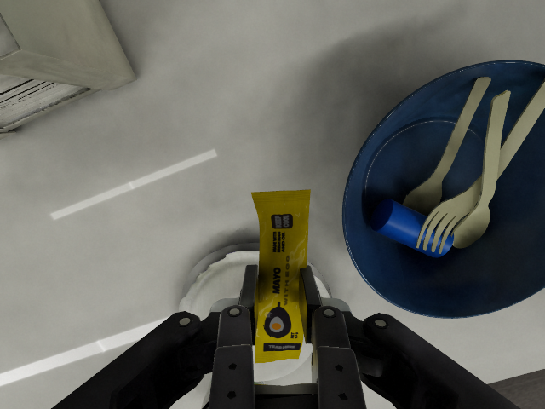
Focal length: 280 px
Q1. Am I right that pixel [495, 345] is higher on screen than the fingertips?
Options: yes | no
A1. no

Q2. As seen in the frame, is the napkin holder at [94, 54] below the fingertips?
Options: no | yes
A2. no

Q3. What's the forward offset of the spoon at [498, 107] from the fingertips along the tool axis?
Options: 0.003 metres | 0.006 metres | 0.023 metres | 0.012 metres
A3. 0.023 metres

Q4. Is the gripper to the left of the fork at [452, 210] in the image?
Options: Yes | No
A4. Yes

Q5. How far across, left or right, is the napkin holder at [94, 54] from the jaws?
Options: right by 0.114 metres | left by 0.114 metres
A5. left by 0.114 metres

